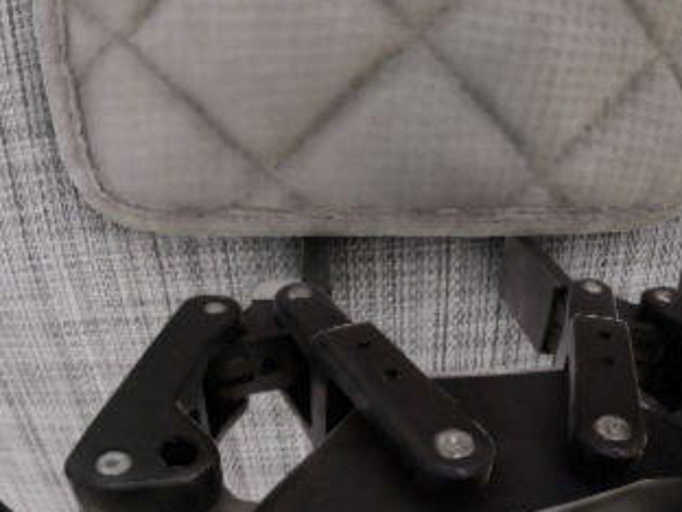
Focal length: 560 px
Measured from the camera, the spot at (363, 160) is 14 cm away.
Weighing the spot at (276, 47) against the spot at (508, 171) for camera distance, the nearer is the spot at (276, 47).
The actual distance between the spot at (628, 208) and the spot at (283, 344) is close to 11 cm.
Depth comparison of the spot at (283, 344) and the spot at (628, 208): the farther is the spot at (628, 208).
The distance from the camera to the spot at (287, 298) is 12 cm.
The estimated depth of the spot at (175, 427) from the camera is 8 cm.
